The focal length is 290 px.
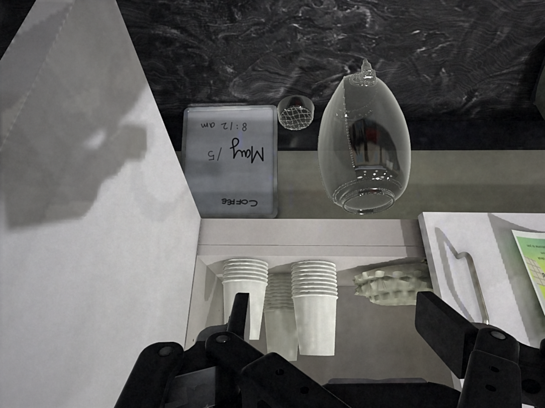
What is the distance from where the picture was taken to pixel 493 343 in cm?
10.1

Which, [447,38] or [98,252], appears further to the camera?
[447,38]

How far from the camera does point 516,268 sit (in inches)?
17.69

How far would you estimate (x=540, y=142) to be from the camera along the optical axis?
0.91m

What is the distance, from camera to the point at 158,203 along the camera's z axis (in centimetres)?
29.4

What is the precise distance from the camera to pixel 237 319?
0.12 metres

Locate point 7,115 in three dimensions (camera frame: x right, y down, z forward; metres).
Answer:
(-0.106, -0.036, 0.118)

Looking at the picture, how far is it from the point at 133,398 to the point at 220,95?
2.897ft

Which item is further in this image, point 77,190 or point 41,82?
point 77,190

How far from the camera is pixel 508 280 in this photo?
1.449ft

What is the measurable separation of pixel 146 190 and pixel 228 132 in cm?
66.5

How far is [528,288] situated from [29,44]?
609mm

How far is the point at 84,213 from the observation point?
0.17m

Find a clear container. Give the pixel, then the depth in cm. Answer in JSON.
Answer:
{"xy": [378, 172], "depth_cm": 64.1}

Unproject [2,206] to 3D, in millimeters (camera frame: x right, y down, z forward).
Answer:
(-104, 1, 113)

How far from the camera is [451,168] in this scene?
35.52 inches

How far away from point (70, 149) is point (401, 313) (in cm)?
75.6

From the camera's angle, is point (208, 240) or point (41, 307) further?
point (208, 240)
